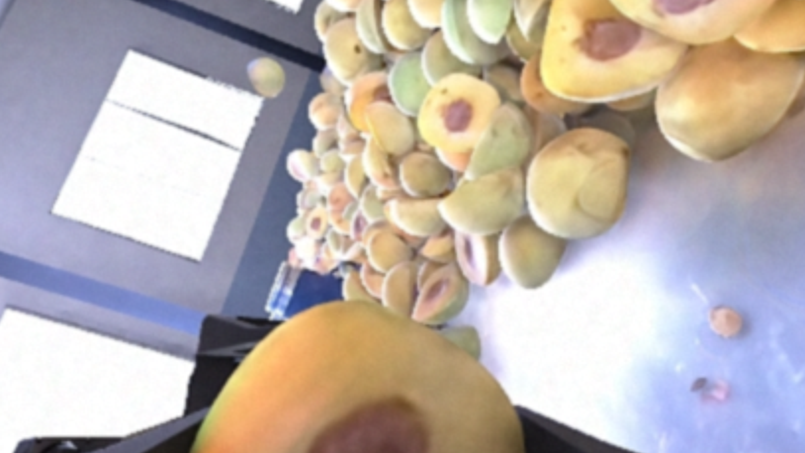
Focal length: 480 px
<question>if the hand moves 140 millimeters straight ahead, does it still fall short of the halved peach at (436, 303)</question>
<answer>yes</answer>
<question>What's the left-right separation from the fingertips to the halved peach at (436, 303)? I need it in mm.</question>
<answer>61 millimeters to the right</answer>
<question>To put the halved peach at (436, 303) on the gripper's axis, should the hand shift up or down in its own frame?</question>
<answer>down</answer>
